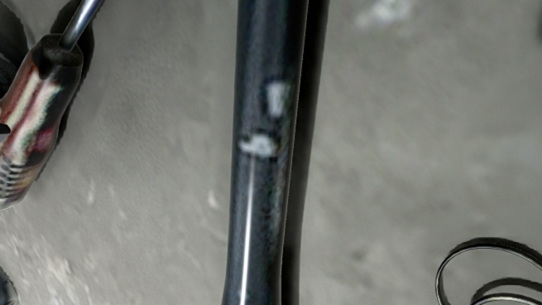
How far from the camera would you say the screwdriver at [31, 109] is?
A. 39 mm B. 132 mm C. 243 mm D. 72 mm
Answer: C
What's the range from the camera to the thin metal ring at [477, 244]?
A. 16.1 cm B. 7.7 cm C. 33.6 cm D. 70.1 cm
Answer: A
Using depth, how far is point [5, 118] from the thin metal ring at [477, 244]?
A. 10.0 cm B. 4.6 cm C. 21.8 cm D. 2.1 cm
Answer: C
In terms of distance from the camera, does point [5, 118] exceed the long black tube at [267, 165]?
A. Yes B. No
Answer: A
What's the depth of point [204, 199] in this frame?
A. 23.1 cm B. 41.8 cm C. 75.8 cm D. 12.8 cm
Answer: A
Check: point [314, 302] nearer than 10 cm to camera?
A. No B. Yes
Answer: A
